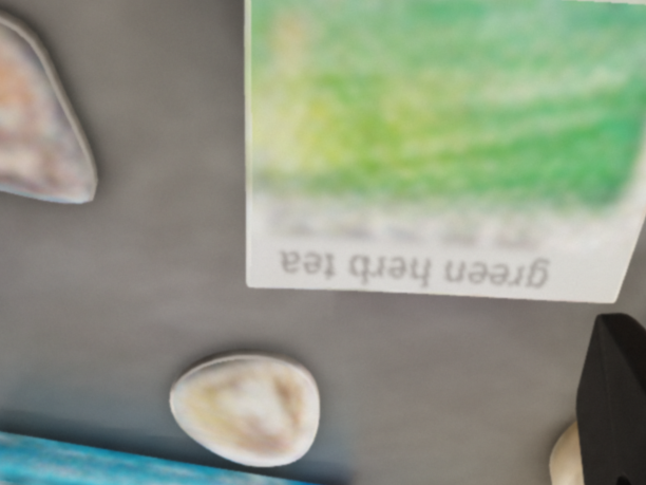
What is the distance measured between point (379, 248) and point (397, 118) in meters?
0.03

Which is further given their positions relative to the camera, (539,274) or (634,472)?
(539,274)

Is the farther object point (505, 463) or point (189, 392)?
point (505, 463)

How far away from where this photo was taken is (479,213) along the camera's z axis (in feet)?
0.63

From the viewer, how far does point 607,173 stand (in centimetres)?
18.3

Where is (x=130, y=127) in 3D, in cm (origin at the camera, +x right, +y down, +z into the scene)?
(-5.6, -3.3, 26.7)

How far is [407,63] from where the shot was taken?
16.8 centimetres

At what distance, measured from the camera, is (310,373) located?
1.103 ft

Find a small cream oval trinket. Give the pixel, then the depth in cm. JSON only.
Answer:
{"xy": [257, 400], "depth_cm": 34.1}

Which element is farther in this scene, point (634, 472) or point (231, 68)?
point (231, 68)

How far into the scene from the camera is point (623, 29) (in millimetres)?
161

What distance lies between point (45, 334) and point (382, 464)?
0.469 ft

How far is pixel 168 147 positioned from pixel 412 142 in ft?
0.37

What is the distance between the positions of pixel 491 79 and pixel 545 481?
25.4cm

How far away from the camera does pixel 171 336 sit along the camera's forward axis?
0.33m

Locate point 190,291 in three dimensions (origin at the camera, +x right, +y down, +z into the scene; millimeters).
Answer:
(-45, 16, 310)

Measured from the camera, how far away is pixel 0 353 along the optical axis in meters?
0.33

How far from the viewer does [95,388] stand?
0.34m
